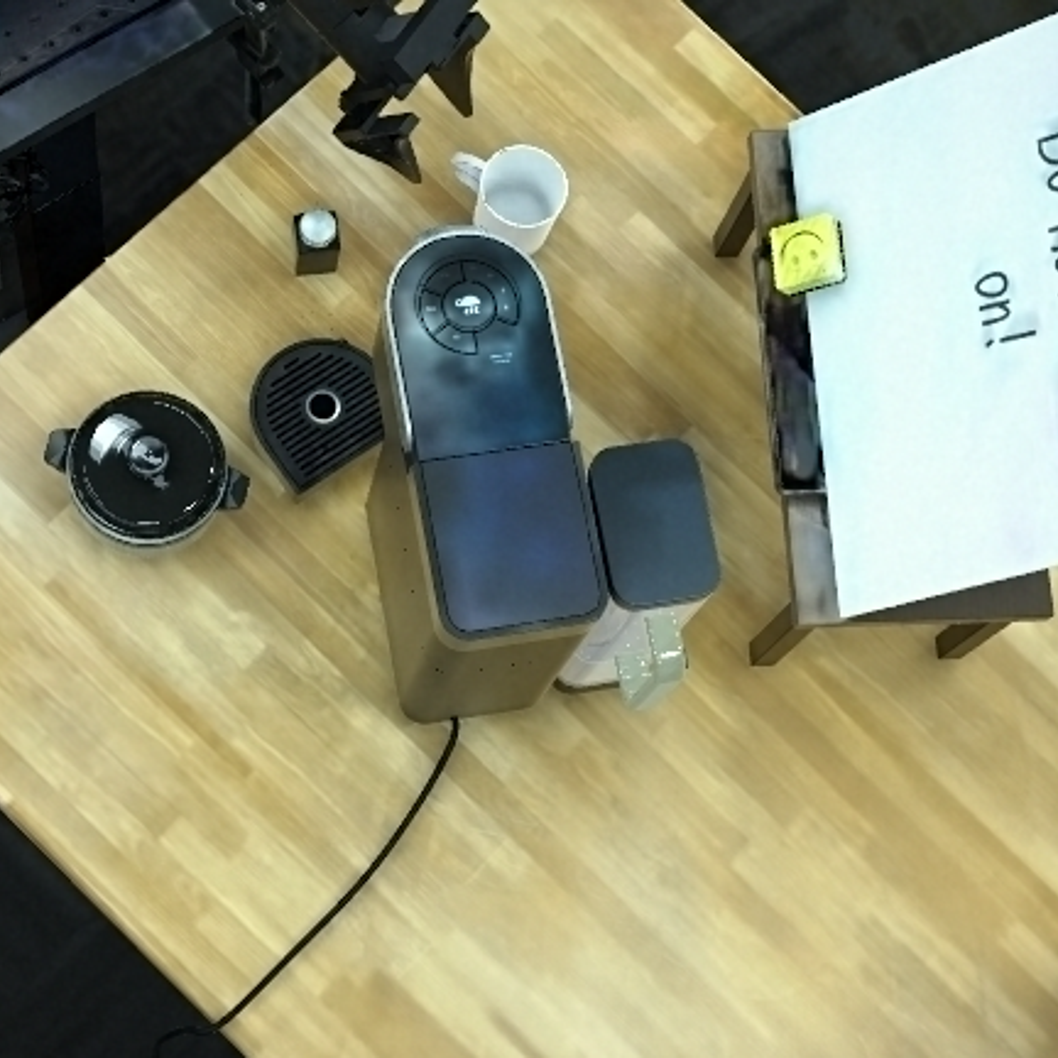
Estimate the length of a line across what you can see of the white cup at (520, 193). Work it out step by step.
Physical size ≈ 10.1 cm
Opposite edges: (453, 157), (558, 214)
Size in the image = √((558 − 453)² + (214 − 157)²) = 119 px
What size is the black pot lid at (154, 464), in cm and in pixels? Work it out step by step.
Physical size ≈ 12.1 cm
Opposite edges: (69, 464), (225, 464)
Size in the image = 225 − 69 = 156 px
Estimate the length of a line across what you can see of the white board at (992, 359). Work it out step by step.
Physical size ≈ 39.4 cm
Opposite edges: (949, 59), (1024, 573)
Size in the image = √((1024 − 949)² + (573 − 59)²) = 519 px
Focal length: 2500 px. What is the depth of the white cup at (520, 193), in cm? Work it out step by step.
Depth = focal length × physical size / size in the image = 2500 × 10.1 / 119 = 212.2 cm
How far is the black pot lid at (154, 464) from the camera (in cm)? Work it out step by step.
Depth = focal length × physical size / size in the image = 2500 × 12.1 / 156 = 193.9 cm
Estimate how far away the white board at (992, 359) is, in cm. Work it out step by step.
Depth = focal length × physical size / size in the image = 2500 × 39.4 / 519 = 189.8 cm
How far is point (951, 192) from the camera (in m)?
1.835
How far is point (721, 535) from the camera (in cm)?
207.3
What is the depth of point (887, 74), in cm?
303.6
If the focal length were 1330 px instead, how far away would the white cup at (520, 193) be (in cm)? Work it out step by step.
Depth = focal length × physical size / size in the image = 1330 × 10.1 / 119 = 112.9 cm
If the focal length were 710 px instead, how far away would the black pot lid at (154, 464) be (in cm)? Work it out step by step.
Depth = focal length × physical size / size in the image = 710 × 12.1 / 156 = 55.1 cm
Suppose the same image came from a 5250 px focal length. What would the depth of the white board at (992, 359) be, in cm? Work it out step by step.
Depth = focal length × physical size / size in the image = 5250 × 39.4 / 519 = 398.6 cm
